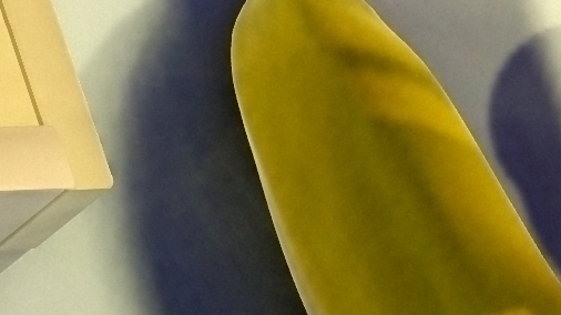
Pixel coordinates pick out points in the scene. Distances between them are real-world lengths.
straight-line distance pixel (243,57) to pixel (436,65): 5 centimetres
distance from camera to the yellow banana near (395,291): 56 centimetres
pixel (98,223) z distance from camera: 57 centimetres
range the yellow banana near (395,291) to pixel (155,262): 4 centimetres
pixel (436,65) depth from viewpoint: 63 centimetres
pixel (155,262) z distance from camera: 58 centimetres
